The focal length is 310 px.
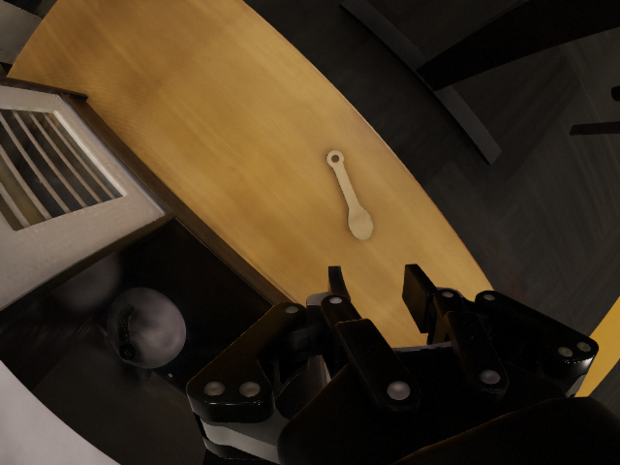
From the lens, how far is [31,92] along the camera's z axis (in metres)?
0.29

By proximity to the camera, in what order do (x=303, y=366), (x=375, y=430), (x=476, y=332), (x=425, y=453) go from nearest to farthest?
(x=425, y=453), (x=375, y=430), (x=476, y=332), (x=303, y=366)

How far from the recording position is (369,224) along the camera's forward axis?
0.51m

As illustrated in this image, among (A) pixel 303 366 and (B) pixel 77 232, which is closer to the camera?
(A) pixel 303 366

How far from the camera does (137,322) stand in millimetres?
367

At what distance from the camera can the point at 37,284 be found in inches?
6.38

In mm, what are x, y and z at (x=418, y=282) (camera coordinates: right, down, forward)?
(52, 24, 141)

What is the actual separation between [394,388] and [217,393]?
45 mm

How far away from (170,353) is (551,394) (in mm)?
447

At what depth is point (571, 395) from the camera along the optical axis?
0.07 metres

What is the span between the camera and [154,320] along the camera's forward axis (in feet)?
1.24

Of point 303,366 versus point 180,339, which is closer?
point 303,366

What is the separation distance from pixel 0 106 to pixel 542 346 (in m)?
0.51

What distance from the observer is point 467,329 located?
88 millimetres

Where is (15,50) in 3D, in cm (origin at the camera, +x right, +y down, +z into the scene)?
(-74.2, -45.7, 43.3)

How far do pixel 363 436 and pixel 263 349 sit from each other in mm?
43

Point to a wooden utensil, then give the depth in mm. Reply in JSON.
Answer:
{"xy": [360, 220], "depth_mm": 509}

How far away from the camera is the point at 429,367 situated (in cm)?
8.3
